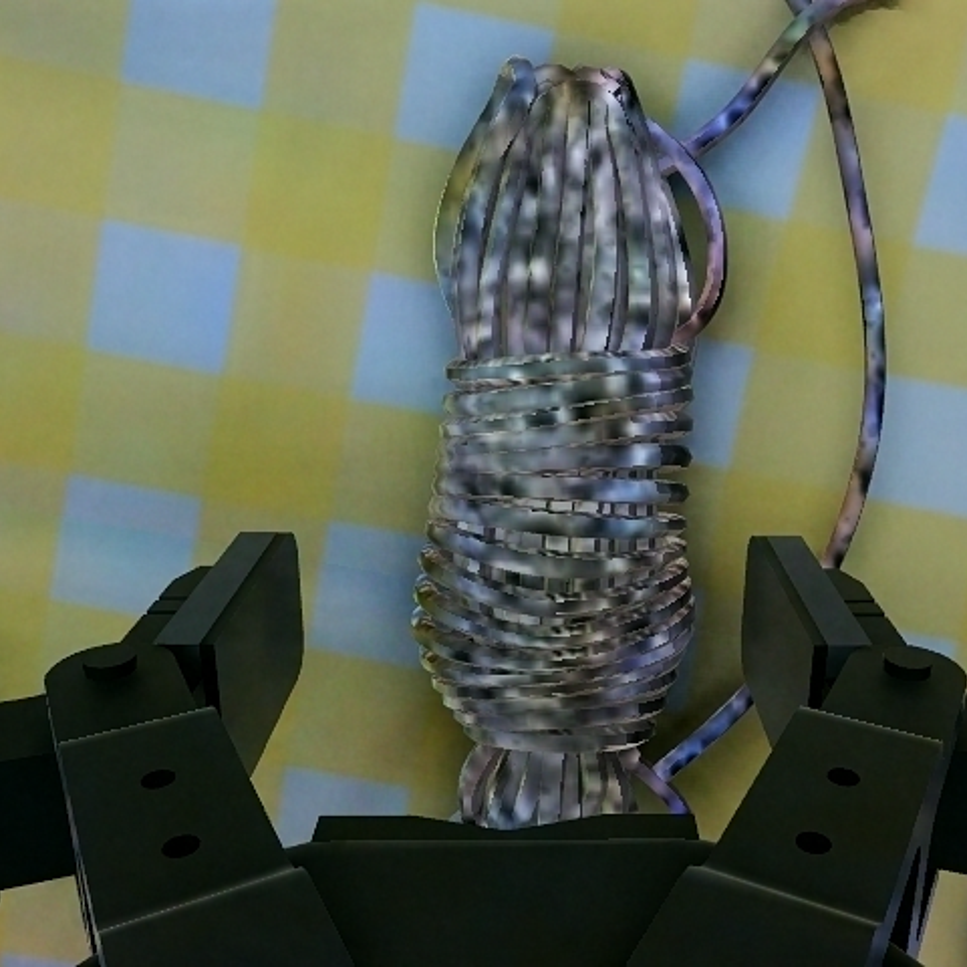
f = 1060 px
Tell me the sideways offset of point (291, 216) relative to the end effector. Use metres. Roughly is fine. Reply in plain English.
0.05 m left to line up with point (291, 216).

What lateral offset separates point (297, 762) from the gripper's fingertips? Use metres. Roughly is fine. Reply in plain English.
About 0.05 m left, I think.

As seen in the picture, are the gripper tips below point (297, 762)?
No.

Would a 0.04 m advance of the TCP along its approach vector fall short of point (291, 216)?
yes

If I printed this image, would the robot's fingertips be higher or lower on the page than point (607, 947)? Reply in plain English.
The robot's fingertips are higher in the image.

